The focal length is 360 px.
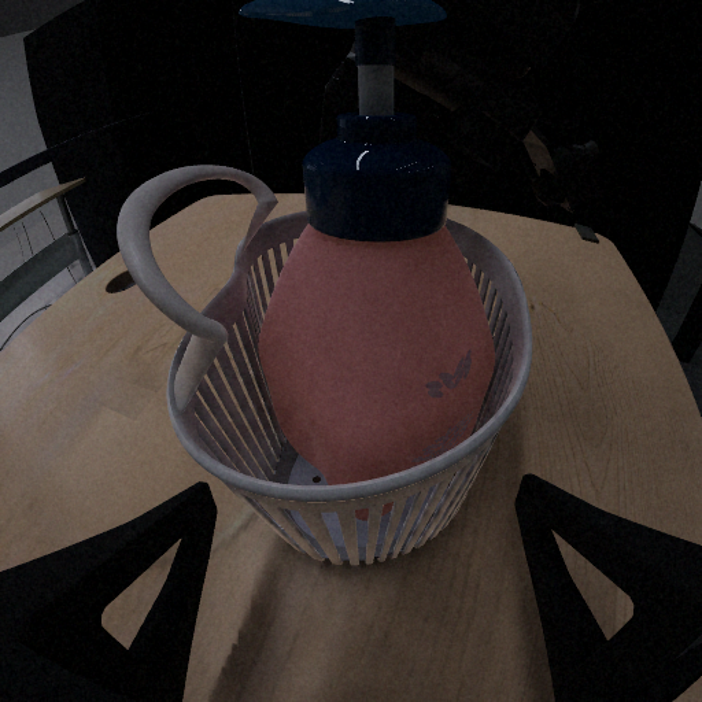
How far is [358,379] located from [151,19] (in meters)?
1.41

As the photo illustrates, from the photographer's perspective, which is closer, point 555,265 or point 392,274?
point 392,274

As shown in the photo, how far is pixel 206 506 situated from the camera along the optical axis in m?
0.10

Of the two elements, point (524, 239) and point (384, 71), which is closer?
point (384, 71)

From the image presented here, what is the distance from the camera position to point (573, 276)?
0.946ft

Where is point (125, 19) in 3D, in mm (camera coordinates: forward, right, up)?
(858, -963, 1413)

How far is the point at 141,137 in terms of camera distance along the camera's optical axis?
4.099 ft

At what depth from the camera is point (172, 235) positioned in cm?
40.5

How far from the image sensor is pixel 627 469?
14.6cm

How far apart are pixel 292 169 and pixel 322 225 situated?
1431 millimetres

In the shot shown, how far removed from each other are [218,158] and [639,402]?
172.4 cm

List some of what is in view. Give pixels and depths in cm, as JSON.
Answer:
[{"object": "white basket", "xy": [309, 520], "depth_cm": 7.3}, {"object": "pink pump bottle", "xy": [358, 303], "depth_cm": 8.2}]

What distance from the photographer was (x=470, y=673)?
91 mm

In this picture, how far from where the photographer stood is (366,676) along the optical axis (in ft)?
0.31

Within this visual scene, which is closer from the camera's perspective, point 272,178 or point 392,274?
point 392,274

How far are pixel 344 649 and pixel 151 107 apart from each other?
1.80 meters

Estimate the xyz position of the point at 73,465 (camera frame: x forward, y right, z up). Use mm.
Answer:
(163, -164, -68)

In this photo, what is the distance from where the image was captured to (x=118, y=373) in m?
0.22
